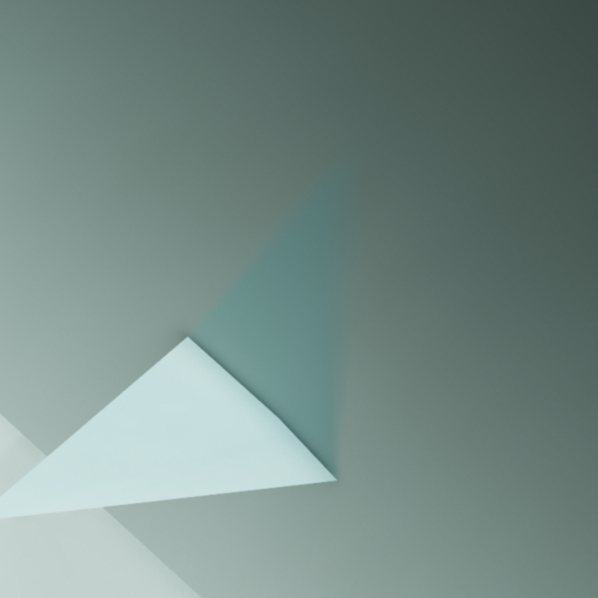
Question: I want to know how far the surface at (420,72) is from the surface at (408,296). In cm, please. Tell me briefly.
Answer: ~10 cm

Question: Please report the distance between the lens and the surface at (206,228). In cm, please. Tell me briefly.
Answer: The surface at (206,228) sits about 52 cm away.

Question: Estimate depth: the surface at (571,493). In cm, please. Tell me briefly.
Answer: I'd say 47 cm.

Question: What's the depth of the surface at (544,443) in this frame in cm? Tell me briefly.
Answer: Roughly 45 cm.

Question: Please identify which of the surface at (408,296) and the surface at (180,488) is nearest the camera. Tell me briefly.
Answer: The surface at (408,296), by the look of it.

